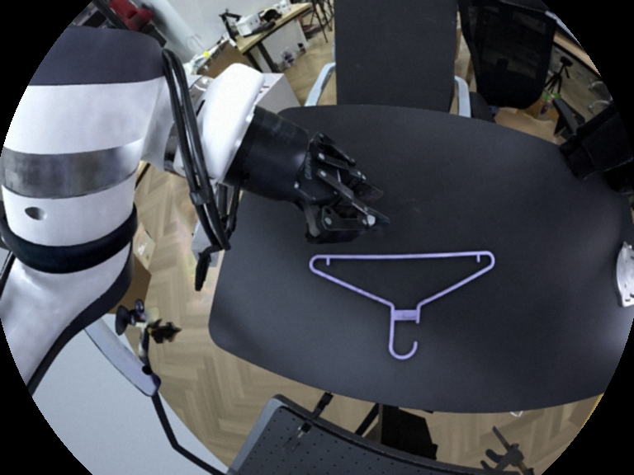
How far is it from the light purple coat hanger at (396, 317) over to the point at (427, 165) (cm)?
Answer: About 33.4 cm.
Find the distance between the light purple coat hanger at (396, 317) and the camera. [cm]
Answer: About 38.5 cm.
From where this photo was taken, how far away is the point at (388, 31) (cm)?
Answer: About 52.7 cm.
depth from camera for the point at (432, 364)
[cm]
Answer: About 34.5 cm.
